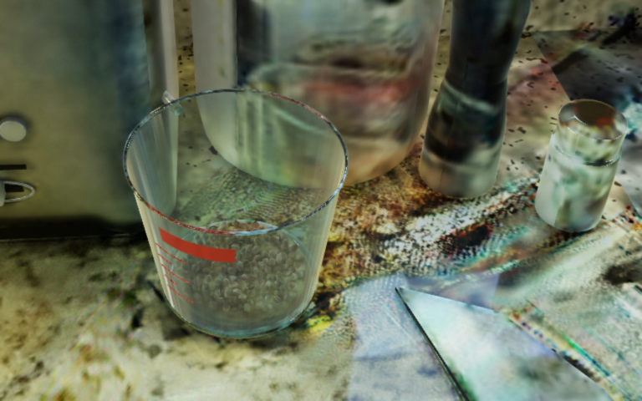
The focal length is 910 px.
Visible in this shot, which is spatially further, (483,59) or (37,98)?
(483,59)

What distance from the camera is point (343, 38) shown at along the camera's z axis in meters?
0.534

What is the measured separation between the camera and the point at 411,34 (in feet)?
1.824

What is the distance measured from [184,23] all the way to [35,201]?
0.235 m

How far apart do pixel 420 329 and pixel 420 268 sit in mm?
51

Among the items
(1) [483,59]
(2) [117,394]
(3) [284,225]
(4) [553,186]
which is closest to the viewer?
(3) [284,225]

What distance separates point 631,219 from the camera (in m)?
0.611

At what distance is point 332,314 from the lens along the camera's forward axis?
0.536m

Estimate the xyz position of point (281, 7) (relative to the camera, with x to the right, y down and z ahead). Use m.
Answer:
(-0.023, -0.111, 0.522)

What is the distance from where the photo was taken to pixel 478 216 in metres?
0.605

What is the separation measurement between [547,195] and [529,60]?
19.6cm

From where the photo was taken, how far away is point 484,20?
528 mm

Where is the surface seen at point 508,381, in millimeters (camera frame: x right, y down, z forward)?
(104, 100, 502)

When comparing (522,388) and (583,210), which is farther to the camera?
(583,210)

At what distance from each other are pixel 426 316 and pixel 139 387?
0.170 meters

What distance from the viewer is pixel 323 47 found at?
536 mm

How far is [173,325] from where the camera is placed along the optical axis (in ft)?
1.721
